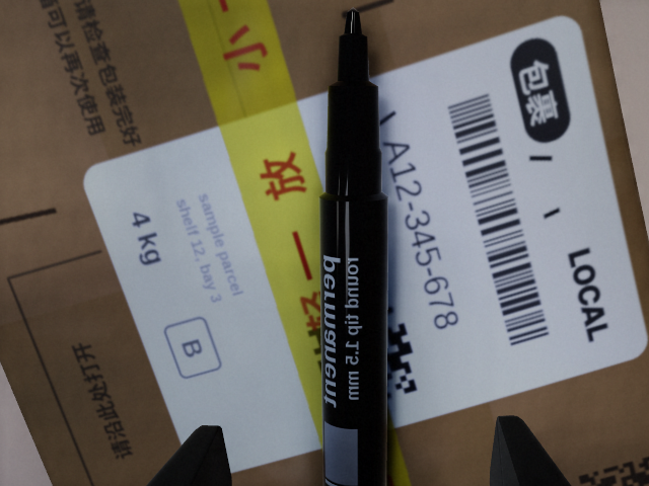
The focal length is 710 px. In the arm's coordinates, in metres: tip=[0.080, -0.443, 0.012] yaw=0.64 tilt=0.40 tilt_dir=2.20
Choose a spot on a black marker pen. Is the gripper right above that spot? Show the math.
Black marker pen: at (345, 244)
Going straight down, the gripper lands at: (366, 344)
Gap right in the picture ≈ -0.004 m
Gap up in the picture ≈ 0.021 m
Picture right, in the arm's axes = (cos(yaw), sin(yaw)) = (cos(0.64), sin(0.64)) = (0.802, 0.597)
Picture up, in the arm's axes = (-sin(yaw), cos(yaw)) = (-0.597, 0.802)
Move = gap right * picture right + gap up * picture up = -0.004 * (0.802, 0.597) + 0.021 * (-0.597, 0.802) = (-0.016, 0.014) m
New position = tip + move = (0.080, -0.443) + (-0.016, 0.014) = (0.064, -0.429) m
Length of the move = sqrt((-0.016)^2 + 0.014^2) = 0.021 m
Lined up (within 0.02 m)? 0.021 >= 0.02, so no
